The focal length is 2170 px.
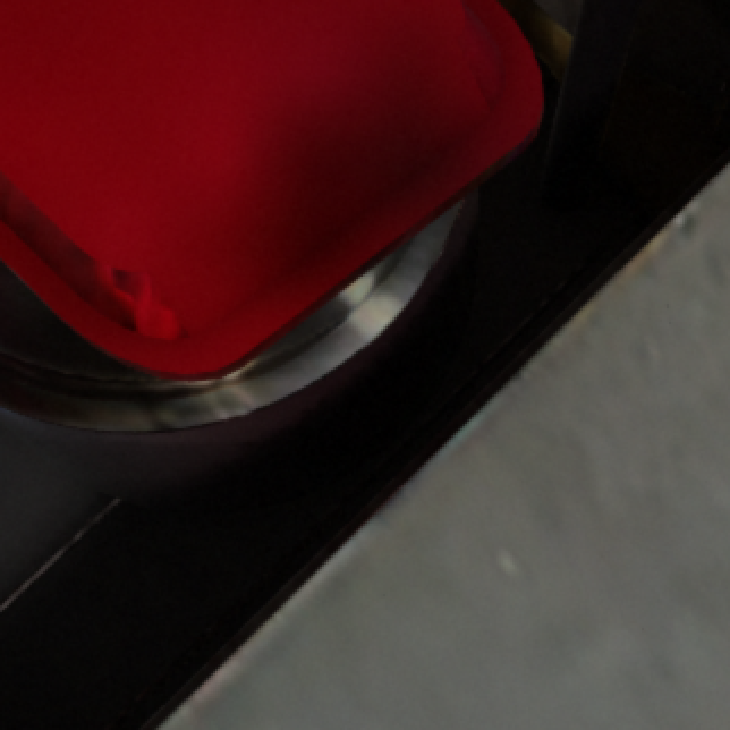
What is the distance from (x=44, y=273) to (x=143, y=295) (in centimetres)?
3.4

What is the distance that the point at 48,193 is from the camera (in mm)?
490

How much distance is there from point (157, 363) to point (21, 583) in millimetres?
258

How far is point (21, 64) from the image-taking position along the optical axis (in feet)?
1.633

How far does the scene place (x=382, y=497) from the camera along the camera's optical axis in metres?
0.624

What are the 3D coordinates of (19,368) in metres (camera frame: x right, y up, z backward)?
(-0.094, -0.001, -0.601)

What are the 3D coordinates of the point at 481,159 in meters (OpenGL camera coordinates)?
(0.028, 0.049, -0.513)

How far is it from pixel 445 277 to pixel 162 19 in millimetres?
171

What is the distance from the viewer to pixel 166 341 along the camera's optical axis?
0.508 metres

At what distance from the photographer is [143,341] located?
508 millimetres

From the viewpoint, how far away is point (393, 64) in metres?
0.491

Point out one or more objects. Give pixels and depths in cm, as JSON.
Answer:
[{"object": "red container", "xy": [221, 60], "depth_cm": 49.5}]

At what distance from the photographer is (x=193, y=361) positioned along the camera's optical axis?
506mm

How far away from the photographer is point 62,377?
59.7cm
